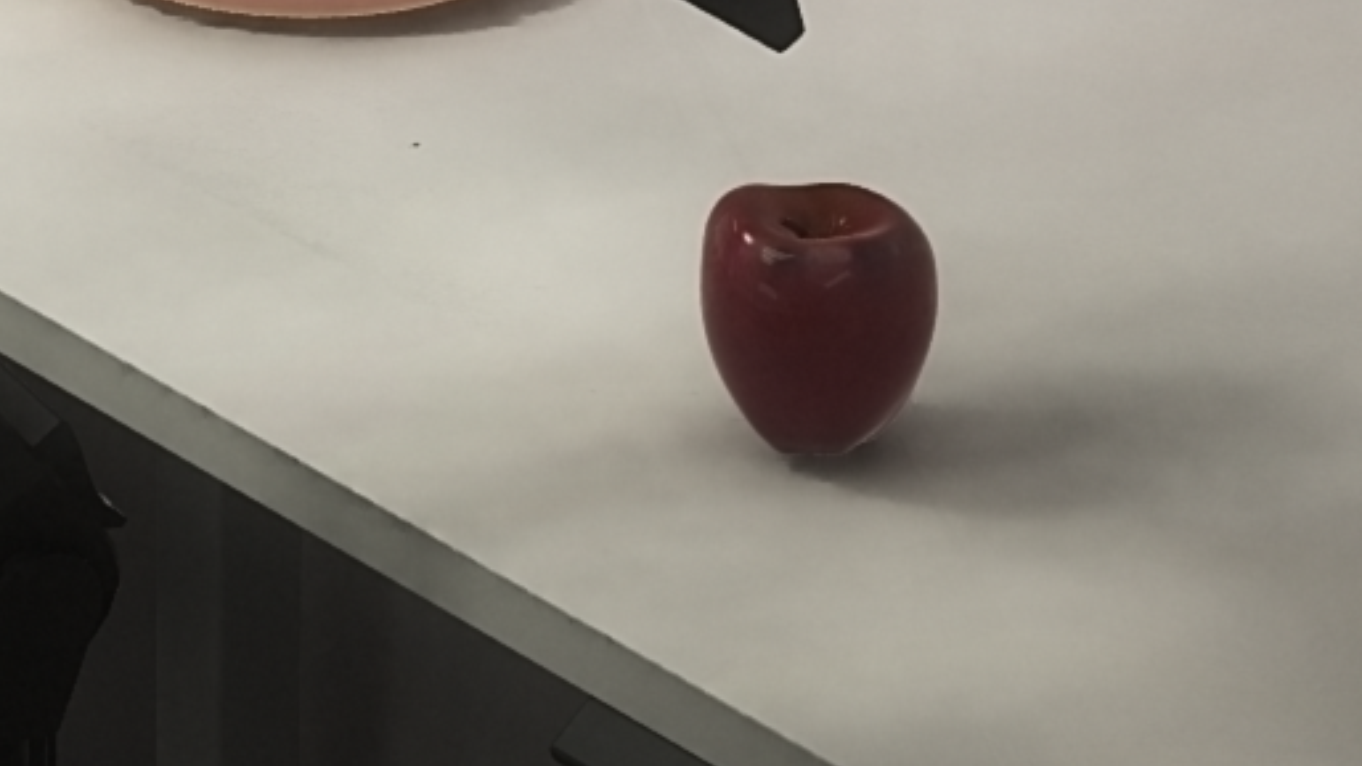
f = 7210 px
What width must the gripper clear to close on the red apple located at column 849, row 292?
0.07 m
